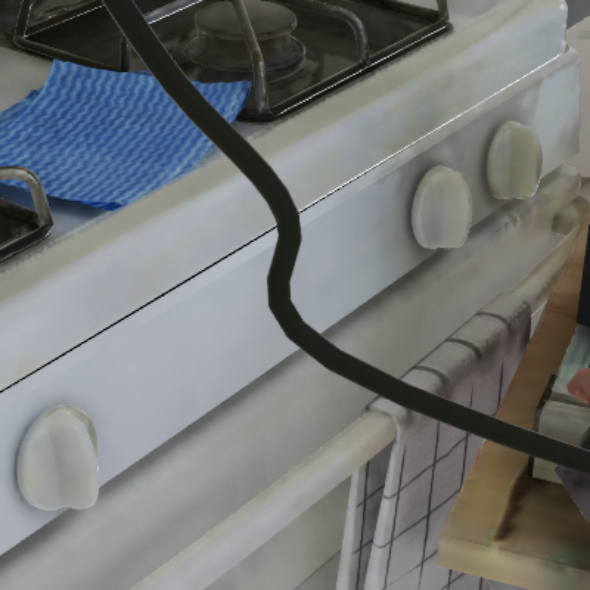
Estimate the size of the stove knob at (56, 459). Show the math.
Real size ≈ 5.0 cm
Edges: (54, 405), (59, 508)
Apparent size = √((59 − 54)² + (508 − 405)²) = 103 px
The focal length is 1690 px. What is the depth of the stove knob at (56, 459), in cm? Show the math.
Distance = focal length × real size / apparent size = 1690 × 5.0 / 103 = 82.0 cm
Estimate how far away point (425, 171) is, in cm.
103.0
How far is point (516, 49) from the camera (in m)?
1.100
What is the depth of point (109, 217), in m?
0.856
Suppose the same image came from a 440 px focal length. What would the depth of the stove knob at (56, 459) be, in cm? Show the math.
Distance = focal length × real size / apparent size = 440 × 5.0 / 103 = 21.4 cm
